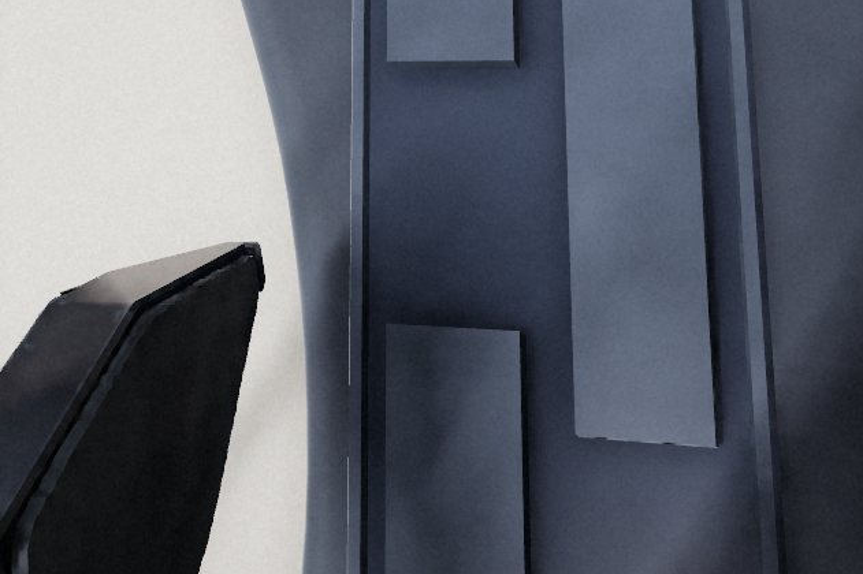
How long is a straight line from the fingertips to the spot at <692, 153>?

0.6 inches

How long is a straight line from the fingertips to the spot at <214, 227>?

3.1 inches

